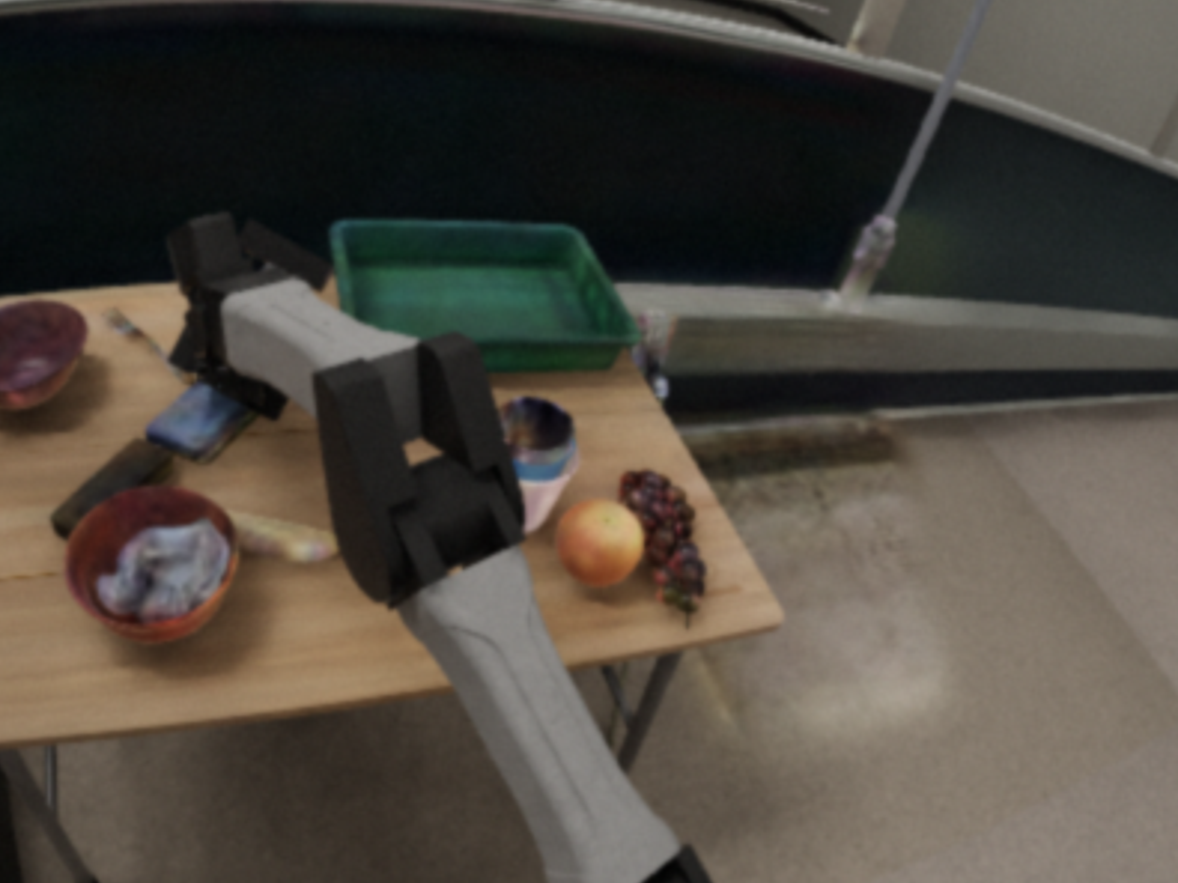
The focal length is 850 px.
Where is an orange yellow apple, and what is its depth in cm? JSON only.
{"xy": [597, 529], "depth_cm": 72.4}
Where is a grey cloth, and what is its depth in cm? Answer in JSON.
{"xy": [195, 556], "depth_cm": 62.6}
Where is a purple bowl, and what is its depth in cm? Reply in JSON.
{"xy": [19, 359], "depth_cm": 73.8}
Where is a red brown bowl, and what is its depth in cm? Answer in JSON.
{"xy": [144, 505], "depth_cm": 62.1}
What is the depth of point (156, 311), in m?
0.87
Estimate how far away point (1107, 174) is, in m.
1.71
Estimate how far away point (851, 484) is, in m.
1.77
